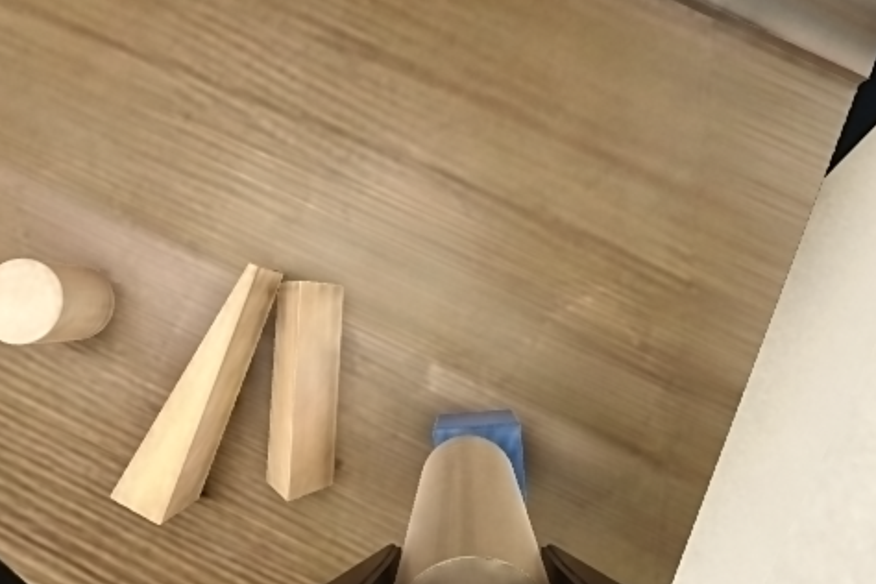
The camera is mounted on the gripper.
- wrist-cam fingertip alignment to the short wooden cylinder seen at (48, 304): 140 mm to the left; 11 mm up
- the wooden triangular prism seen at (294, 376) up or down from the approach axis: down
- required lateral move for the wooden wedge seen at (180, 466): left
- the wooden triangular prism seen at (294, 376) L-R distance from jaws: 59 mm to the left
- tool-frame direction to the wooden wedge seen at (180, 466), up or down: down
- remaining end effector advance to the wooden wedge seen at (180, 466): 65 mm
